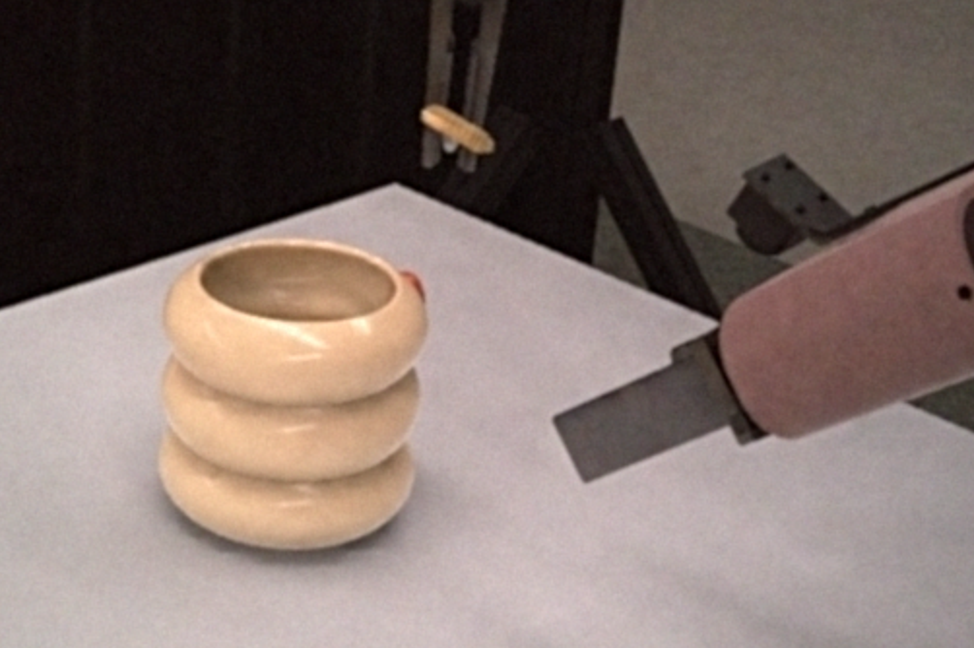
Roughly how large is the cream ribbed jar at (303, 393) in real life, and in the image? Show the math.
True span: about 10.3 cm
Opposite edges: (161, 390), (420, 397)
Apparent span = sqrt((420 - 161)^2 + (397 - 390)^2) = 259 px
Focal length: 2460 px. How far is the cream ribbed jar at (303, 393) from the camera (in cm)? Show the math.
Depth = focal length * true span / apparent span = 2460 * 10.3 / 259 = 97.8 cm
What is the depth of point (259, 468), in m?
0.95
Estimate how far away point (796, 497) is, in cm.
105.4
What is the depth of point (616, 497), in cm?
104.1
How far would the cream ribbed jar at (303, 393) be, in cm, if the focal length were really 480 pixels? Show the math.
Depth = focal length * true span / apparent span = 480 * 10.3 / 259 = 19.1 cm
